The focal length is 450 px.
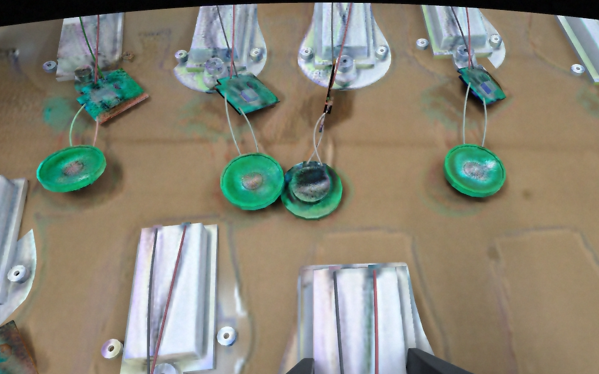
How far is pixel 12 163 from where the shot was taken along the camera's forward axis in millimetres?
234

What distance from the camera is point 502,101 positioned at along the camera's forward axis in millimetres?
241

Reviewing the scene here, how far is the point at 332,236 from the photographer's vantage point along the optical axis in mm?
202

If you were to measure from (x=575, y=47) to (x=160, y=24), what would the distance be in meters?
0.252

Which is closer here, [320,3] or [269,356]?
[269,356]

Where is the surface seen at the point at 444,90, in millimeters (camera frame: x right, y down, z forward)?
(81, -54, 248)

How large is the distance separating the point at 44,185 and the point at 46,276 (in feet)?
0.131

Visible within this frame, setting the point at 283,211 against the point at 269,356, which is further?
the point at 283,211

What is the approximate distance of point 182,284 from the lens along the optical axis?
180 mm

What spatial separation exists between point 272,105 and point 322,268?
0.122m

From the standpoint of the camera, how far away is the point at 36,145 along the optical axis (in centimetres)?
24.0

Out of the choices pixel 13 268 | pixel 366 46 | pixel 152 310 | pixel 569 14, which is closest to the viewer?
pixel 569 14

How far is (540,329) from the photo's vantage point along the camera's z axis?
17.4cm

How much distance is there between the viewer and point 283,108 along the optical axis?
246 millimetres

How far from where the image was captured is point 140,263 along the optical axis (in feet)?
0.612

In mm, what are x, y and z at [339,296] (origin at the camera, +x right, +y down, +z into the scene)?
(12, 32, 132)

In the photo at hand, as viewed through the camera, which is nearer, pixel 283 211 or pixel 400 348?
pixel 400 348

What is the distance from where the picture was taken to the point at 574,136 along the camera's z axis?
0.225 meters

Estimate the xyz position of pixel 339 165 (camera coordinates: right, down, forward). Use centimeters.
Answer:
(2.0, -1.1, 22.3)

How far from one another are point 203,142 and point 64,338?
107 mm

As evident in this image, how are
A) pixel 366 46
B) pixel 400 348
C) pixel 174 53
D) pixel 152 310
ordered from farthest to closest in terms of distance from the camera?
pixel 174 53 → pixel 366 46 → pixel 152 310 → pixel 400 348

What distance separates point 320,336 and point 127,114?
0.583ft

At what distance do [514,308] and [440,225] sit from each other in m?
0.046
